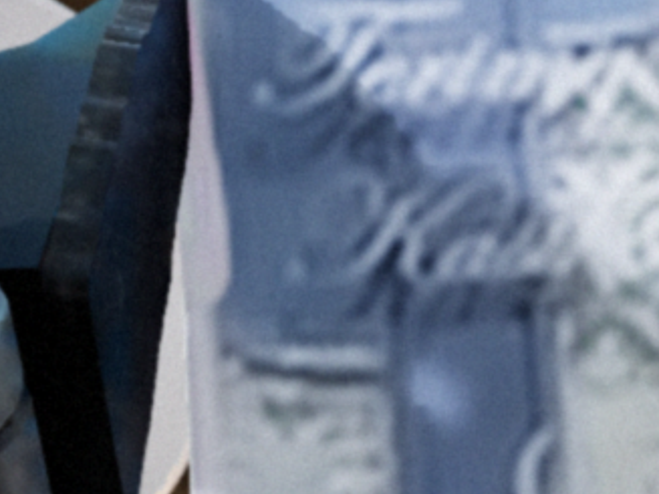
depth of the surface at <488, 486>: 13 cm
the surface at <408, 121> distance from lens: 13 cm
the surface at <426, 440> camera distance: 13 cm
